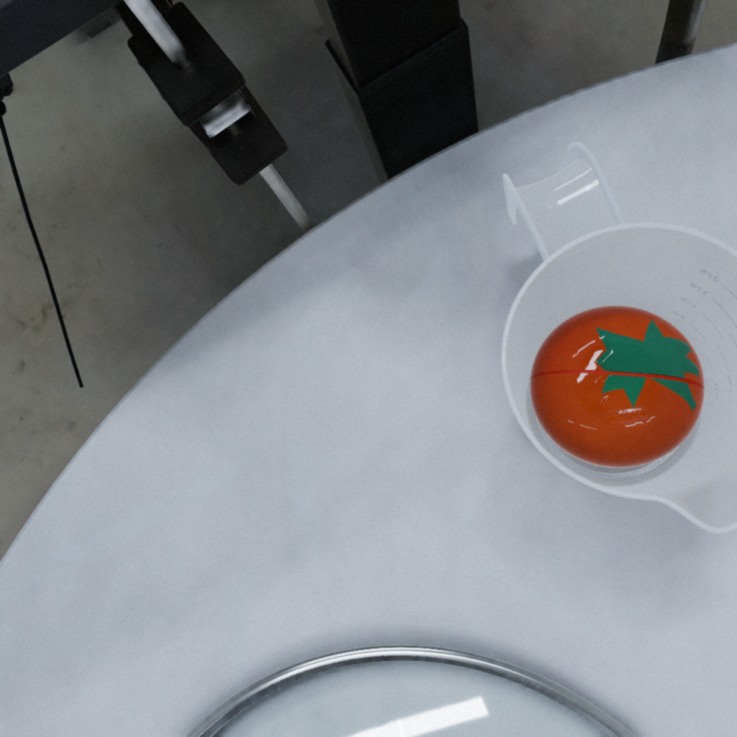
**Question:** Please report the distance between the lens and the point at (201, 55). In centimetres, please.
**Answer:** Approx. 23.0 cm.

**Question:** Which one is less deep in the scene, the point at (330, 556) or the tomato at (602, 371)?
**Answer:** The tomato at (602, 371).

**Question:** Please report the distance between the lens and the point at (46, 299). In centimetres, please.
**Answer:** Approx. 120.8 cm.

**Question:** Judging from the image, how far is the point at (330, 556) from the tomato at (602, 371), in centimetres?
**Answer:** Approx. 13.3 cm.

**Question:** From where this photo was taken, how far away is the point at (92, 135), in centimetres?
**Answer:** Approx. 125.5 cm.

**Question:** Please tell me the depth of the point at (470, 609) as seen from the camera. In centimetres, please.
**Answer:** Approx. 30.2 cm.

